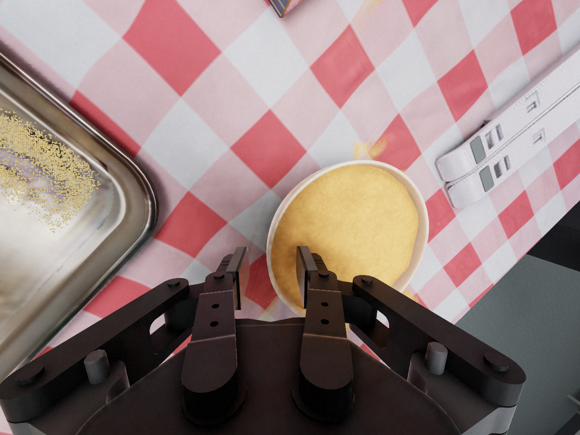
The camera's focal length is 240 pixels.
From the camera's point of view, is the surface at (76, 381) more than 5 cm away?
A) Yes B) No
A
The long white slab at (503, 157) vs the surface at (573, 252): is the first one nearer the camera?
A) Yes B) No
A
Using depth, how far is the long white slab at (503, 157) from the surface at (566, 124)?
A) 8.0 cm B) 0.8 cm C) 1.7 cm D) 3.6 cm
A
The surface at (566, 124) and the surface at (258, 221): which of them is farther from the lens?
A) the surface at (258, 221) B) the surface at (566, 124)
B
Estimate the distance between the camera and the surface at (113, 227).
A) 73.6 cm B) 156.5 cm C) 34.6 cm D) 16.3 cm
D
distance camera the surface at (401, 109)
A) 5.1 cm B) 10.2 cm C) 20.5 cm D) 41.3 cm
C
